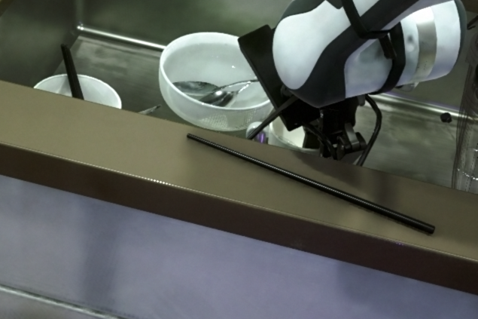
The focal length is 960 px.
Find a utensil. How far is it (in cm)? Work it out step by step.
Location: (427, 227)
Opposite edges: (187, 134), (434, 230)
Size in the image = √((434 - 187)² + (230 - 134)²) = 265 px
True size ≈ 24.9 cm
Depth = focal length × true size / size in the image = 960 × 24.9 / 265 = 90.2 cm
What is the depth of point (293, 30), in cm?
85.0
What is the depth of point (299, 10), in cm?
84.7
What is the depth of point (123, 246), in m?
0.96
